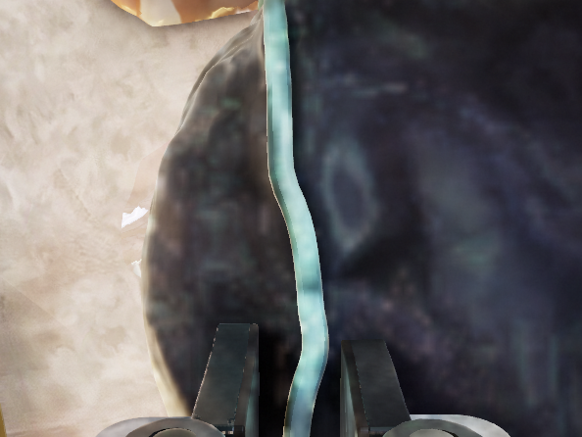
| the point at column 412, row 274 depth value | 117 millimetres. |
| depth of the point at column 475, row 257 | 115 millimetres. |
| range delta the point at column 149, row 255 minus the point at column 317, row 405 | 38 millimetres. |
